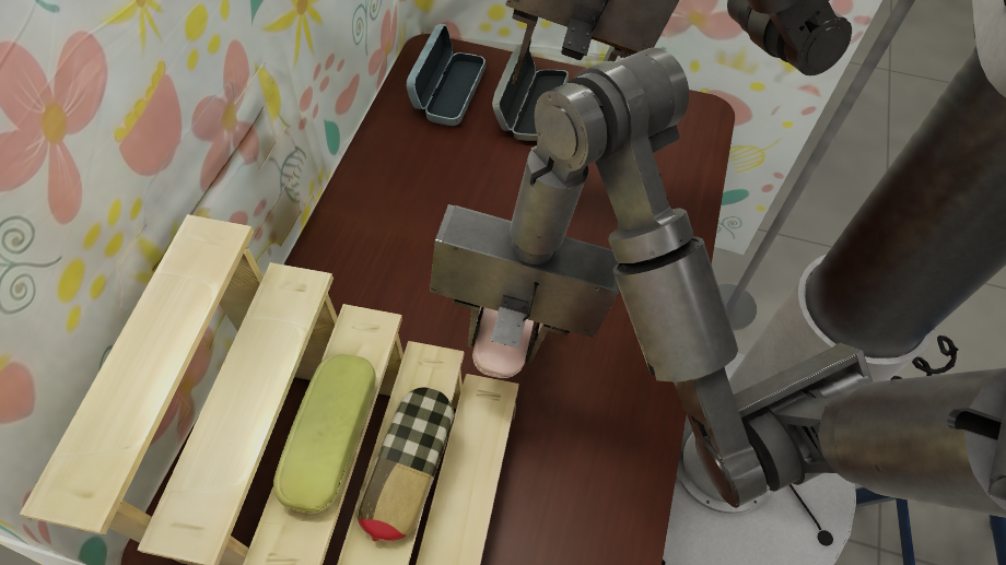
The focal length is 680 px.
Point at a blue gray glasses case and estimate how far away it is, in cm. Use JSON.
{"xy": [440, 82], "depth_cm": 116.8}
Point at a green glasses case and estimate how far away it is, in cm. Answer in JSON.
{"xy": [303, 467], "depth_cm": 62.8}
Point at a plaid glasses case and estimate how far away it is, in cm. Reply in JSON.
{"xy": [422, 428], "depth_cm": 71.3}
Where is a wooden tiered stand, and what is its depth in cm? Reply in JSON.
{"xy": [247, 405], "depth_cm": 63.3}
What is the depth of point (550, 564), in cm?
78.9
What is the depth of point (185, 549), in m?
0.567
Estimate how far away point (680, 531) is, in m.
1.266
